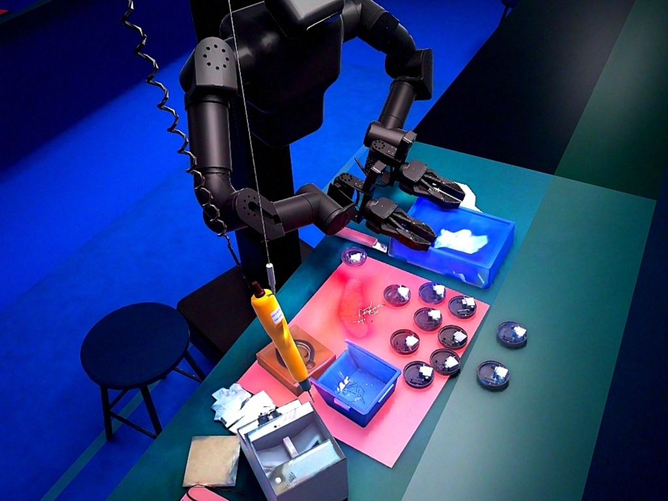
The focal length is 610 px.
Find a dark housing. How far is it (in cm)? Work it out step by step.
Location: (492, 379)
Opposite edges: (481, 363), (503, 385)
Size in the image = √((503 - 481)² + (385 - 363)²) = 31 px
Actual size ≈ 6.6 cm
Distance from the camera = focal length × actual size / size in the image = 610 × 6.6 / 31 = 129.9 cm
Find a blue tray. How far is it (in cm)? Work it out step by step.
Location: (368, 363)
Opposite edges: (333, 408), (375, 355)
Size in the image = √((375 - 333)² + (408 - 355)²) = 68 px
Actual size ≈ 13.4 cm
Distance from the camera = focal length × actual size / size in the image = 610 × 13.4 / 68 = 120.2 cm
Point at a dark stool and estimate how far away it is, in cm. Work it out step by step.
Location: (141, 354)
Opposite edges: (99, 386), (191, 355)
Size in the image = √((191 - 99)² + (386 - 355)²) = 97 px
Actual size ≈ 29.4 cm
Distance from the camera = focal length × actual size / size in the image = 610 × 29.4 / 97 = 184.9 cm
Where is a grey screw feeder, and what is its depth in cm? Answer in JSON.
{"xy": [273, 446], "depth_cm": 105.0}
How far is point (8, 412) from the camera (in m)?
2.181
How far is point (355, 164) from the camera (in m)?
3.245
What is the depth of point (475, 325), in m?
1.358
